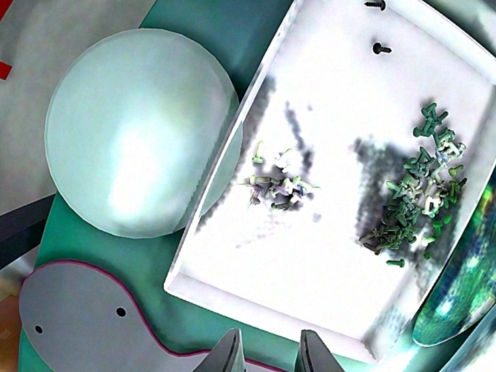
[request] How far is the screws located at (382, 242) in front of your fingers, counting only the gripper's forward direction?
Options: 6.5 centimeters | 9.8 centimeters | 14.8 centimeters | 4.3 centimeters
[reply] 6.5 centimeters
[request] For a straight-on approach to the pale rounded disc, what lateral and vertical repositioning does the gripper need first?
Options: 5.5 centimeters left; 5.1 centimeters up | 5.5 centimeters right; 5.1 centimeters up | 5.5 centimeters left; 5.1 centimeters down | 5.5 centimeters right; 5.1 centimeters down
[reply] 5.5 centimeters left; 5.1 centimeters up
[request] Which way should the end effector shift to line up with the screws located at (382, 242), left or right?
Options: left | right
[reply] right
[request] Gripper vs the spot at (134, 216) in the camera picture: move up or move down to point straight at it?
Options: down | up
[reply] up
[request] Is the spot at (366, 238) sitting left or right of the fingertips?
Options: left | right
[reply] right
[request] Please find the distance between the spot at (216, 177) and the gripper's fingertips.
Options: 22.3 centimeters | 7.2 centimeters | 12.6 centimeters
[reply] 7.2 centimeters
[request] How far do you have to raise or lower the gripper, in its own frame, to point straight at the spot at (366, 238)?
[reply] 0.4 centimeters up
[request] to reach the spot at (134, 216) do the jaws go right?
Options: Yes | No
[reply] No
